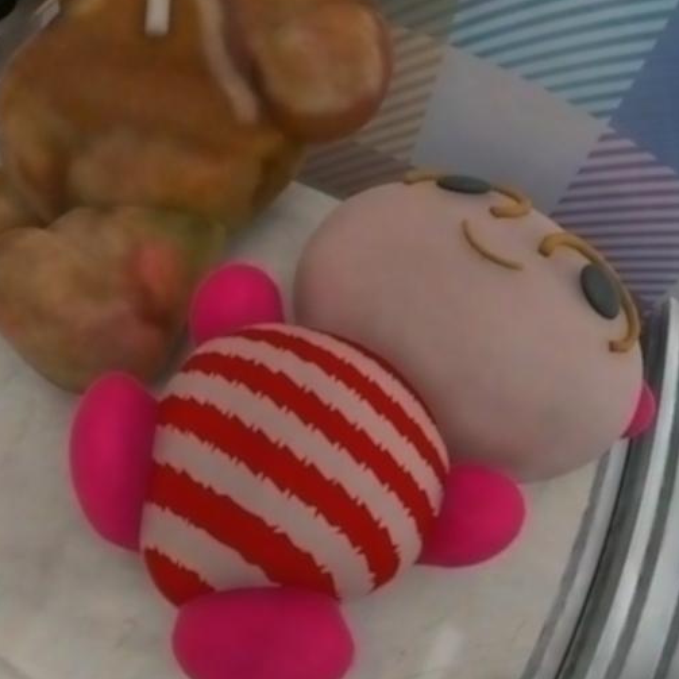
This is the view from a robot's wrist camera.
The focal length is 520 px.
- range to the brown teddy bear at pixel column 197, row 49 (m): 0.16
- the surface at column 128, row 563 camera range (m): 0.16
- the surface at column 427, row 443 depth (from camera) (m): 0.13
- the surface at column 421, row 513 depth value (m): 0.12
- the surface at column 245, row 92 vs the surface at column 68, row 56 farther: surface at column 245, row 92
